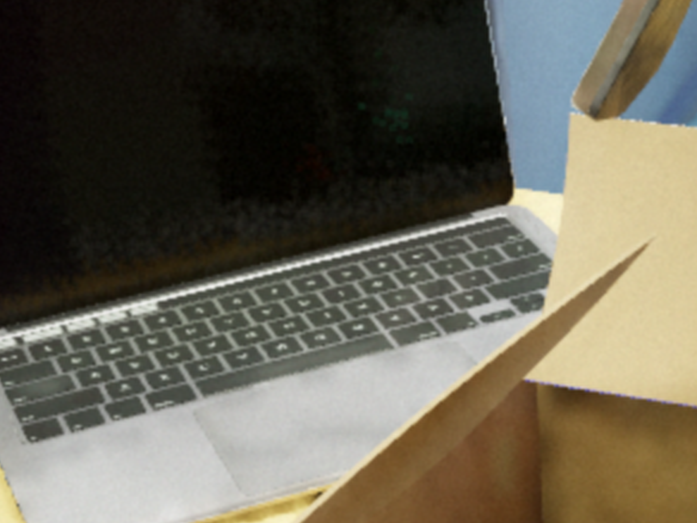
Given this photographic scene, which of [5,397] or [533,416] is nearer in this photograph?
[533,416]

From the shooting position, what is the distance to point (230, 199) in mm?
1120

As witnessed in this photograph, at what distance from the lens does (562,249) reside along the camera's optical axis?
547 mm

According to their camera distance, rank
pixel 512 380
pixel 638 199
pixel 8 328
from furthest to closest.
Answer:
1. pixel 8 328
2. pixel 638 199
3. pixel 512 380

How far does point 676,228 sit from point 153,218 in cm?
60.2

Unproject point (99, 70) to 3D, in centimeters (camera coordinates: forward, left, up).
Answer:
(108.7, 12.2, 9.3)

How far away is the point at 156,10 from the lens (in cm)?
109.0

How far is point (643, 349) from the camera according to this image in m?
0.533

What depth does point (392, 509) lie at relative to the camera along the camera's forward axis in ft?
1.675

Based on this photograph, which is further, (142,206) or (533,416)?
(142,206)

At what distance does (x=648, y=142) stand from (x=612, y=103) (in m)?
0.103

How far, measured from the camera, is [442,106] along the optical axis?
1.146 metres

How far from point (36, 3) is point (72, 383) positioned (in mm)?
186

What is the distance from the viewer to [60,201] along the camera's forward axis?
109.3 centimetres

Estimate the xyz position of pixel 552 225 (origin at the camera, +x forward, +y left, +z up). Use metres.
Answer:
(1.162, -0.106, 0.019)

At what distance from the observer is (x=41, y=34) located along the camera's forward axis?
1075 mm

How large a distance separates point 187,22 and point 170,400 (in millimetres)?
199
